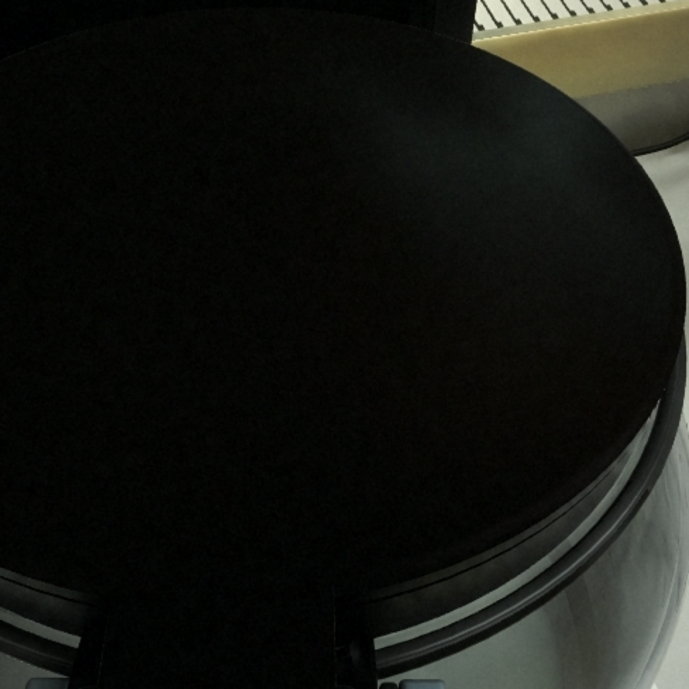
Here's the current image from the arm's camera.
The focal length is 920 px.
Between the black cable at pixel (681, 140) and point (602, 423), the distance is 21.8 in.
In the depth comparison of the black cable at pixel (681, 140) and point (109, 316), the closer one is point (109, 316).
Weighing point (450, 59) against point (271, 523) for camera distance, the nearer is point (271, 523).
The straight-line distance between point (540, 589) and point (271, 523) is 1.2 in.
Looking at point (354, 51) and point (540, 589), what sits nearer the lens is point (540, 589).
